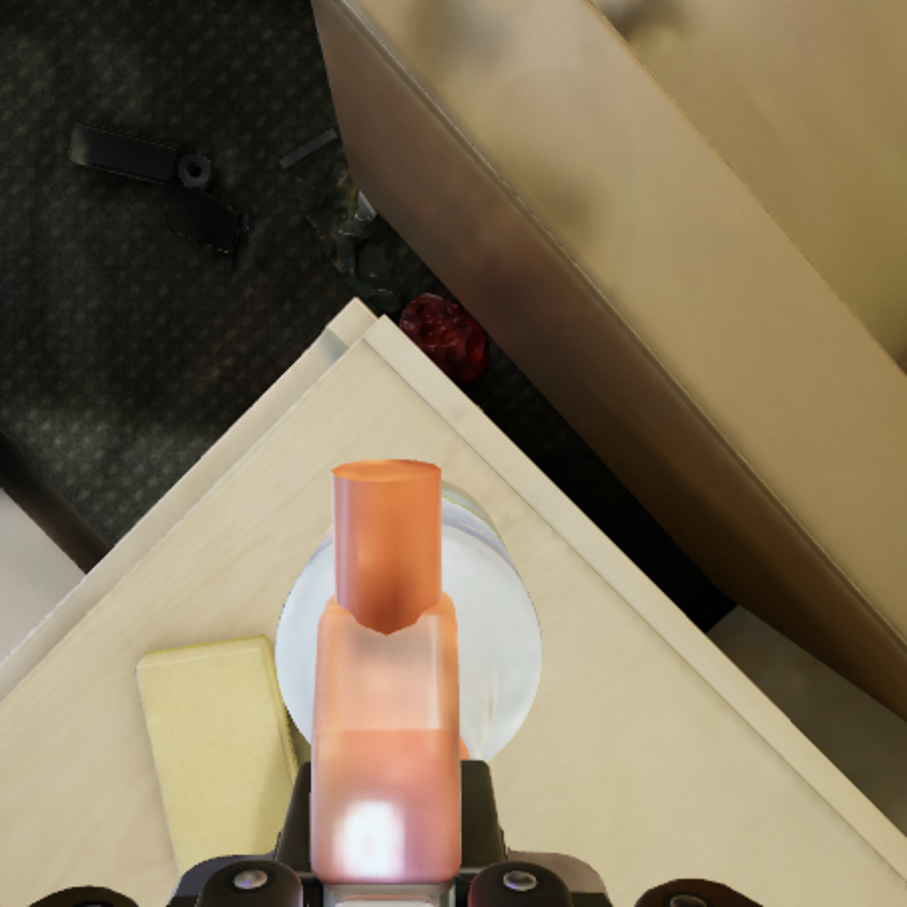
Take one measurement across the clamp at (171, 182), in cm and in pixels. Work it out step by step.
Physical size: about 24.3 cm
Edges: (87, 122), (244, 234)
Size in pixels = sqrt((244 - 87)^2 + (234 - 122)^2) = 193 px
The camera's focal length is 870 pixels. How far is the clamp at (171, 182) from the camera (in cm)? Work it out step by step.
Distance = focal length * physical size / size in pixels = 870 * 24.3 / 193 = 109.5 cm
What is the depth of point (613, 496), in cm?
121.2
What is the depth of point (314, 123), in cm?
116.0
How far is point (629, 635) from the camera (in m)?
0.473
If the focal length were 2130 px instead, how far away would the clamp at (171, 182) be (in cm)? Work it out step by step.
Distance = focal length * physical size / size in pixels = 2130 * 24.3 / 193 = 268.2 cm
